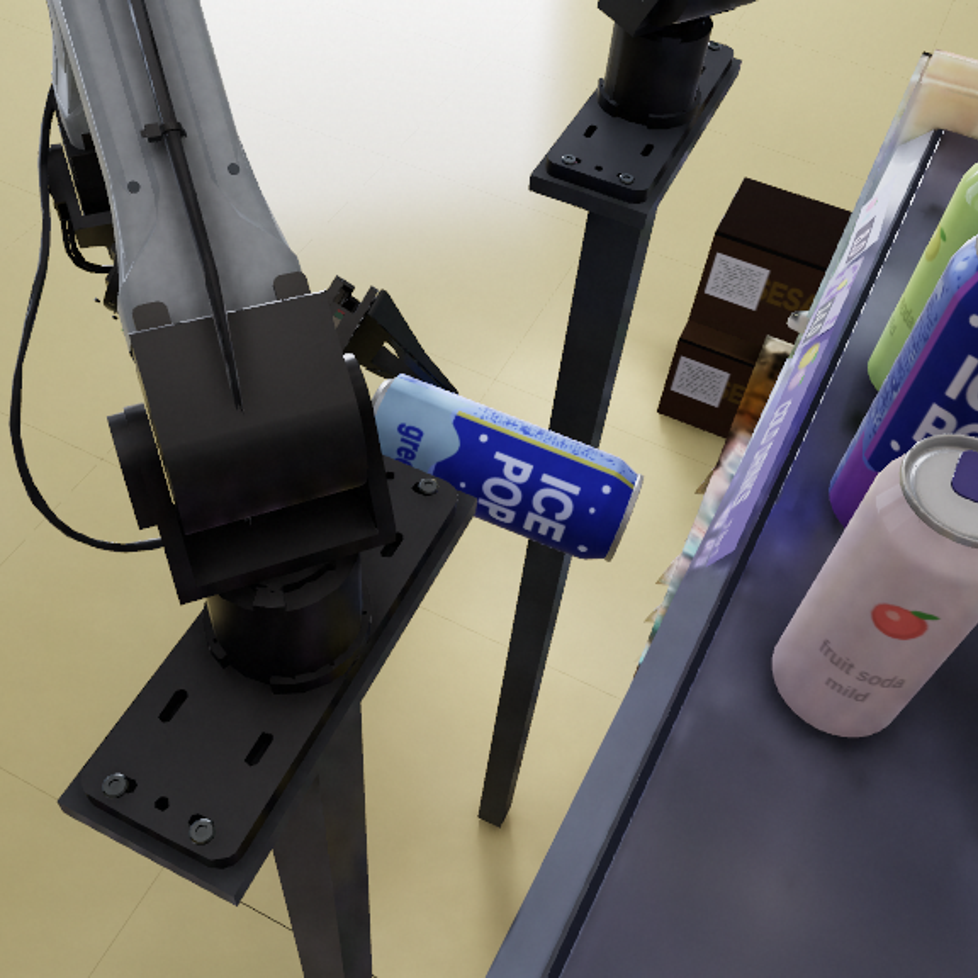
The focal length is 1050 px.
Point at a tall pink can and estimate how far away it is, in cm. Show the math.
Pixel: (883, 583)
Endpoints: (843, 531), (964, 636)
Span in pixels = sqrt((964 - 843)^2 + (636 - 531)^2) = 160 px
True span ≈ 5.7 cm
Depth = focal length * true span / span in pixels = 1050 * 5.7 / 160 = 37.4 cm
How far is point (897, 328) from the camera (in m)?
0.55
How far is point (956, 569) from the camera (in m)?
0.35
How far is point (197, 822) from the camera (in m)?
0.39
